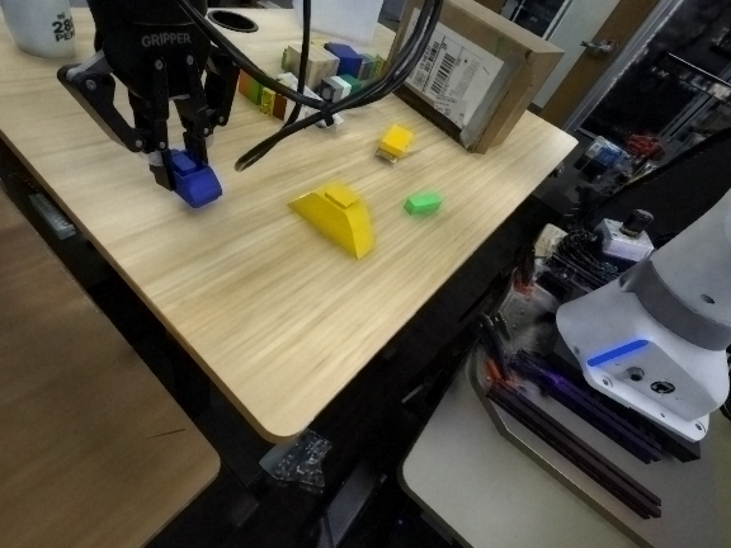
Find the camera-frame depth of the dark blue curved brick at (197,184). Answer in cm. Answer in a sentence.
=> The estimated depth of the dark blue curved brick at (197,184) from the camera is 29.9 cm.
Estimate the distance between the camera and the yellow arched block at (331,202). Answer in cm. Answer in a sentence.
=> Along the camera's viewing axis, the yellow arched block at (331,202) is 34.8 cm out.
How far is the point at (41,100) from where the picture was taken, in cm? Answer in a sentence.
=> The distance from the camera to the point at (41,100) comes out to 35.9 cm.
